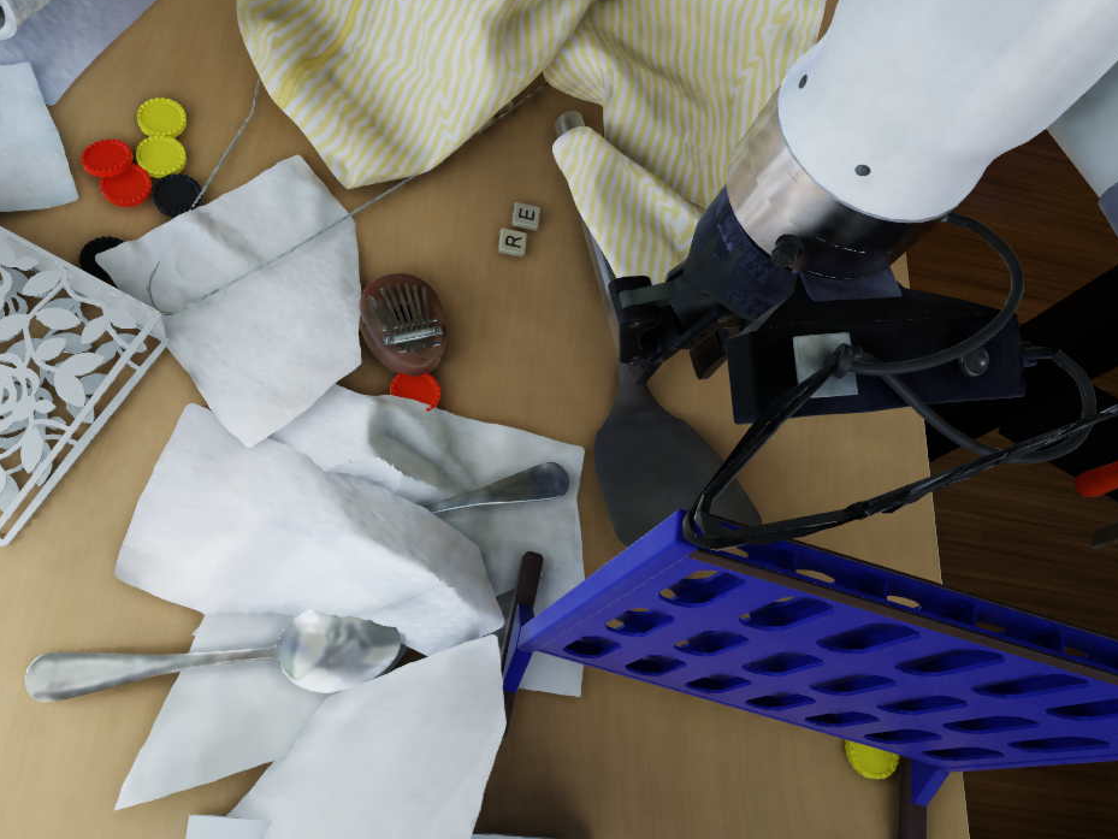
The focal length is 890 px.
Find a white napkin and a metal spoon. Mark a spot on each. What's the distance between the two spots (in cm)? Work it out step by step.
White napkin: at (259, 343), depth ≈ 56.1 cm
Metal spoon: at (315, 650), depth ≈ 49.8 cm
Difference across the image ≈ 18.2 cm
Depth difference = 56.1 − 49.8 = 6.3 cm
Distance = √(difference across the image² + depth difference²) = √(18.2² + 6.3²) = 19.3 cm
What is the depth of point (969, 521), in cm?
148.7
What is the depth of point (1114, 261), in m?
1.785
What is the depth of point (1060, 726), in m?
0.383
